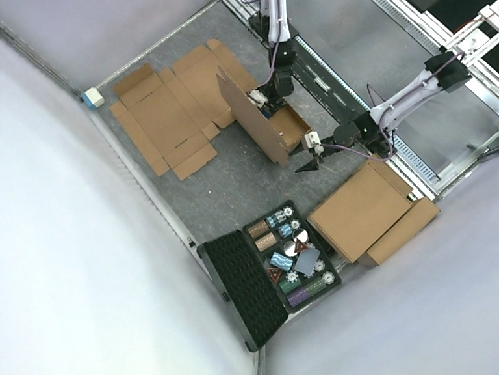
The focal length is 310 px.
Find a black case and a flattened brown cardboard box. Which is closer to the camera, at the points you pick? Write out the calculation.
Black case: at (236, 275), depth ≈ 94.3 cm
Flattened brown cardboard box: at (159, 113), depth ≈ 123.9 cm
Depths: 94.3 < 123.9
Closer: black case
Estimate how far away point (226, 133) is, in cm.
120.9
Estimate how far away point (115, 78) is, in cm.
128.8
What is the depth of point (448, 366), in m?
0.359
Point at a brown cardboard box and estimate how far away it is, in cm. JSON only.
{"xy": [294, 130], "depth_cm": 119.5}
